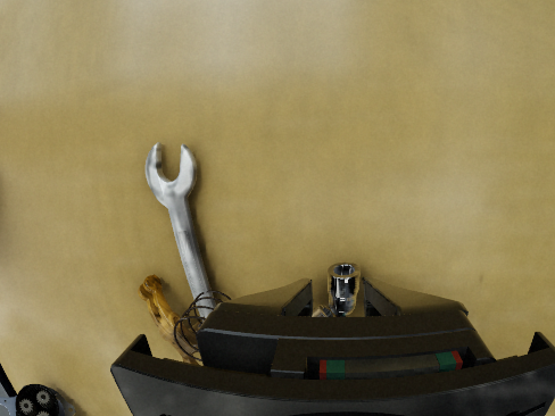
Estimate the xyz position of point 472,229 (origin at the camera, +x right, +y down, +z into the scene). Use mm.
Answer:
(102, 14, 143)

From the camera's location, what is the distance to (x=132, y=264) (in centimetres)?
18.5

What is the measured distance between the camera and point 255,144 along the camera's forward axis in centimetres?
15.2

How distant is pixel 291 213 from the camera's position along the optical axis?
0.16 meters

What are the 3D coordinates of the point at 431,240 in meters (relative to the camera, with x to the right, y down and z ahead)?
(0.079, 0.019, 0.148)

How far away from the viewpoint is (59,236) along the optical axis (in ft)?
0.64

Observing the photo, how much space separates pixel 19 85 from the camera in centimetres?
17.5

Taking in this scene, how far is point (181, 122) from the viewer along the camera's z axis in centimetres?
15.6

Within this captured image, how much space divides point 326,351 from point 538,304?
182 mm

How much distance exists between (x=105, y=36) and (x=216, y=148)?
0.11 meters

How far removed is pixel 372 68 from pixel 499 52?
0.238ft

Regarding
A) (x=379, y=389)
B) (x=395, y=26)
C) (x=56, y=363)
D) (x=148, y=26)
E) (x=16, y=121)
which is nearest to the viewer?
(x=379, y=389)

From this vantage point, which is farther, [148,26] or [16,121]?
[16,121]

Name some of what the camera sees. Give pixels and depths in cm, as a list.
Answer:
- silver combination wrench (188, 254): 16.5 cm
- silver socket (340, 277): 14.5 cm

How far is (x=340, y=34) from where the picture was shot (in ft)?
0.43

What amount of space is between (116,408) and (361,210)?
0.987 ft

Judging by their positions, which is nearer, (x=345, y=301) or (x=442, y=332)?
(x=442, y=332)

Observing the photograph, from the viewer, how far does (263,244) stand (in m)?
0.16
